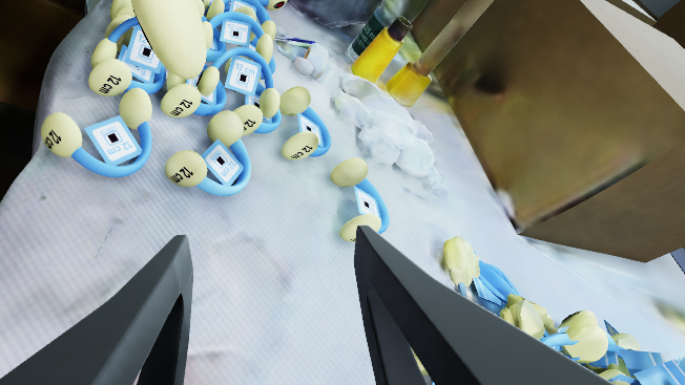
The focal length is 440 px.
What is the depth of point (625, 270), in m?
0.838
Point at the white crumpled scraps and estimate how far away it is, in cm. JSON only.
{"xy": [391, 133], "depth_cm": 68.6}
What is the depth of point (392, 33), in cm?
75.1
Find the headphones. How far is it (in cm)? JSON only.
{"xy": [308, 136], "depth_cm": 55.1}
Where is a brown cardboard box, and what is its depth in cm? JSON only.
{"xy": [631, 122], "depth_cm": 62.4}
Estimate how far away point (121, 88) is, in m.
0.493
